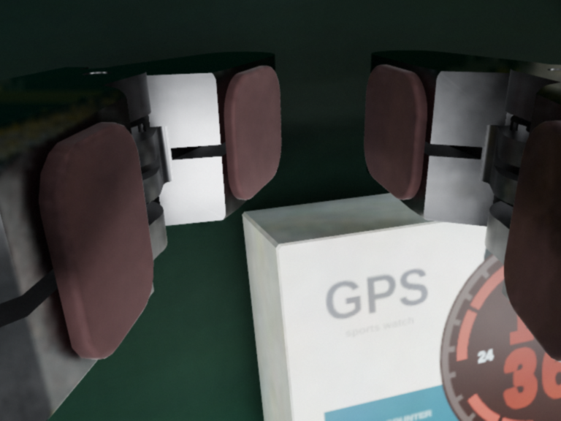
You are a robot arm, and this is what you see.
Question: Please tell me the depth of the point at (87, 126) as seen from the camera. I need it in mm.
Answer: Depth: 65 mm.

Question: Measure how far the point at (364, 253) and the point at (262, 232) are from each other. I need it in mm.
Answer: Just about 34 mm.

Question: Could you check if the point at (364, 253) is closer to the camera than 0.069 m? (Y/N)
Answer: N.

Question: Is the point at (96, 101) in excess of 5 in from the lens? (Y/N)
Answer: N.

